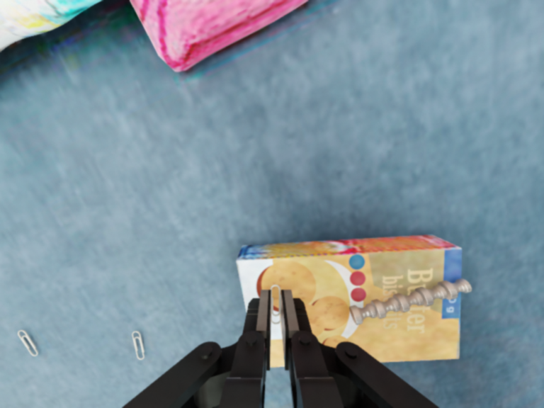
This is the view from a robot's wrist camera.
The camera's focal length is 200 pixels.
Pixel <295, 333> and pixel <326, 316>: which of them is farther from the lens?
pixel <326, 316>

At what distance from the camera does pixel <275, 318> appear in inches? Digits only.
5.9

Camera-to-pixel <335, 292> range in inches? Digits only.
5.7

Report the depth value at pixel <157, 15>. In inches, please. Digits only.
4.8

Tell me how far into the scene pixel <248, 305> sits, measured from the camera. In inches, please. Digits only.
4.7

